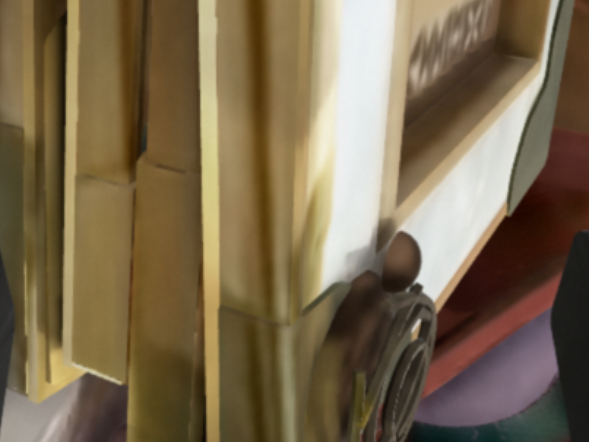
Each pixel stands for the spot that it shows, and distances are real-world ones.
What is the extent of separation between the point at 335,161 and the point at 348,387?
0.037m

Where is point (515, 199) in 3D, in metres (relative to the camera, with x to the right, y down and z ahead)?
(0.062, -0.006, 0.247)

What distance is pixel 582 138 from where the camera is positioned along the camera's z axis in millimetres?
345

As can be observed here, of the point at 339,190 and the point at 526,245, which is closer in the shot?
the point at 339,190

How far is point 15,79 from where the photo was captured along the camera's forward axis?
15.0cm

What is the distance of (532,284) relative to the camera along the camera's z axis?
0.292 m

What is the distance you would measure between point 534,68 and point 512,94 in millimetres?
22

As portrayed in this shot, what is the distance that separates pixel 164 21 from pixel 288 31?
0.033 m

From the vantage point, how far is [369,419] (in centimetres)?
13.1

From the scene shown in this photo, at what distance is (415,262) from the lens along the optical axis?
14.4 cm

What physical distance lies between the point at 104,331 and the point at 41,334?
0.015m

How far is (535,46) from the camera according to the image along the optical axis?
23.0 cm

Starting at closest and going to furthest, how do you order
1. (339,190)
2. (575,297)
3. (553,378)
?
(575,297) → (339,190) → (553,378)

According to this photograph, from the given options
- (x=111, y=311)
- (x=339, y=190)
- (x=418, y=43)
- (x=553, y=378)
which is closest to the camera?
(x=339, y=190)

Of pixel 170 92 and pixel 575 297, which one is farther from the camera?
pixel 170 92

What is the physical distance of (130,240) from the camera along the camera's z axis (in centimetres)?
15.1

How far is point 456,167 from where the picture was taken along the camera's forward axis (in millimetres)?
183

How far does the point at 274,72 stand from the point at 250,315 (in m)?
0.036

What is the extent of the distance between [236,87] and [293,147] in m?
0.011

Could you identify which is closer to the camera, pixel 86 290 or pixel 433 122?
pixel 86 290

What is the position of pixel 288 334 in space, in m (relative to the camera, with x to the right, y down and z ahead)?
(-0.001, 0.016, 0.122)

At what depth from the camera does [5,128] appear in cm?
15.3

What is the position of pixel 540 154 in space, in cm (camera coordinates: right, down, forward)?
(7.4, -2.0, 26.6)
